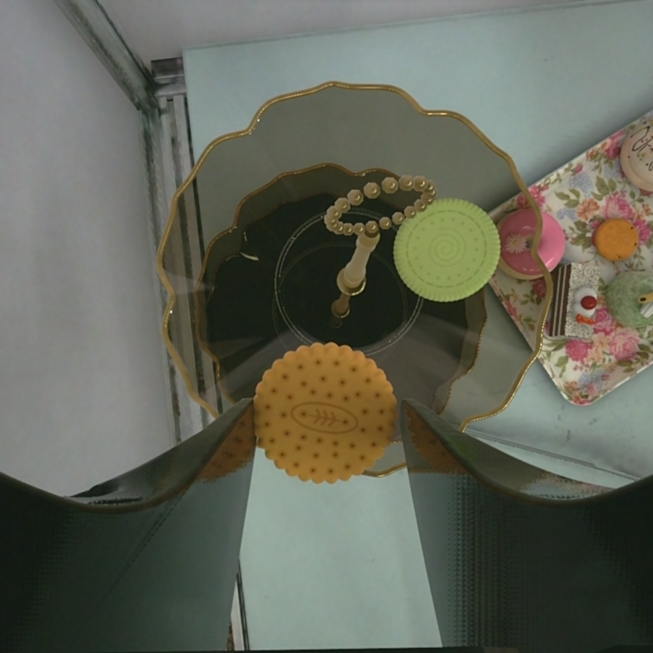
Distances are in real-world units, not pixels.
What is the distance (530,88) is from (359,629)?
0.589 meters

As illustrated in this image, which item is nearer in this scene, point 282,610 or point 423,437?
point 423,437

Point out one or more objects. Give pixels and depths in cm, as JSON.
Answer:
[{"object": "green round cookie", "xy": [453, 247], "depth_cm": 19.6}, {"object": "orange round cookie", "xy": [338, 400], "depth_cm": 14.1}]

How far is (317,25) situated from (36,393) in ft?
1.445

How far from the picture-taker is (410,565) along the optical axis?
0.435 m

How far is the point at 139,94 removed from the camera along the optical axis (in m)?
0.494

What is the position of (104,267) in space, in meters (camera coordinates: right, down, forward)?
(-0.197, -0.052, 0.383)

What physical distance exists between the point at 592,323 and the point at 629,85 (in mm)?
275

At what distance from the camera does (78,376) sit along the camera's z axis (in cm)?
32.1

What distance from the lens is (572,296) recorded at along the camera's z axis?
0.418 m

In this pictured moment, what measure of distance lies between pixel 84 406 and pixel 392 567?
1.076 feet

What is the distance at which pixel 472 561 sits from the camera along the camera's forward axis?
3.16 inches

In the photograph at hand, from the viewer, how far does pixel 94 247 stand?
14.53 inches

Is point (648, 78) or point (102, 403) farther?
point (648, 78)

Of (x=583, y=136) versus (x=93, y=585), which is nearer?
(x=93, y=585)

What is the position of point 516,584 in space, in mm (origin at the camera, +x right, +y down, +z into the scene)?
(27, 37, 62)

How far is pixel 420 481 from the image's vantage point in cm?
12.0

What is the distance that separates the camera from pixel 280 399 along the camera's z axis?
141 mm
